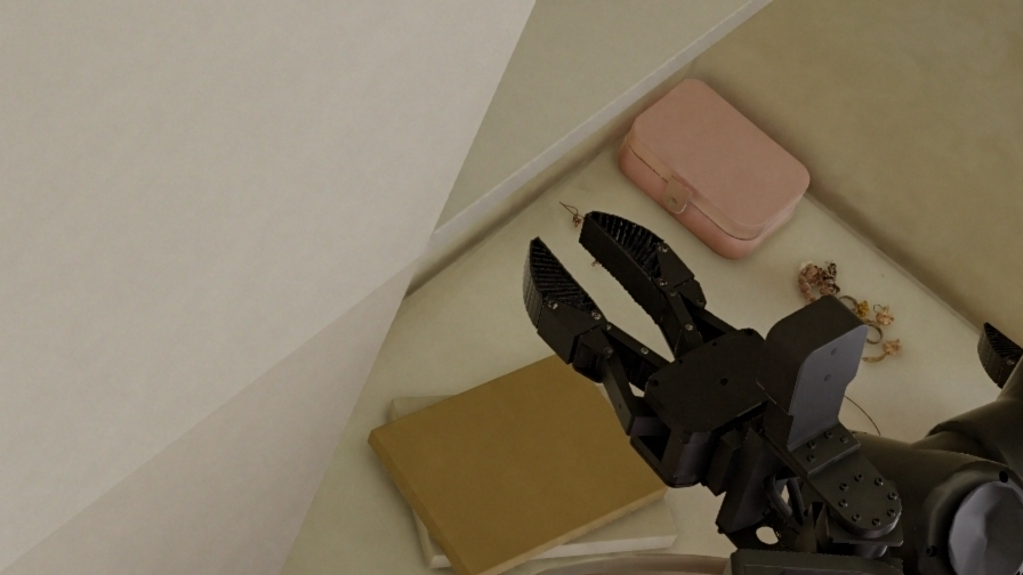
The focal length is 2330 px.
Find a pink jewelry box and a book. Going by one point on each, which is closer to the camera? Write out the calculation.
Pink jewelry box: at (708, 156), depth ≈ 215.0 cm
Book: at (516, 455), depth ≈ 191.7 cm
Depths: 191.7 < 215.0
Closer to the camera: book
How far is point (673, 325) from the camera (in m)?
1.325
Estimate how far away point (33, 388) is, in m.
0.864
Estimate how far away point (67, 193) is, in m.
0.765
